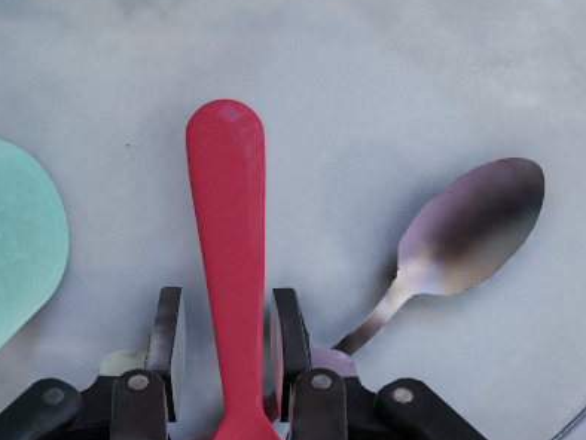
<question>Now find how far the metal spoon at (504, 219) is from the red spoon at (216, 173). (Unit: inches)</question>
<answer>3.6 inches</answer>
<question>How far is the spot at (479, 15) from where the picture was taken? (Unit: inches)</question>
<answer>5.8 inches</answer>
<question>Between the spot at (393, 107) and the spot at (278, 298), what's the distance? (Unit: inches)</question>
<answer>2.7 inches</answer>
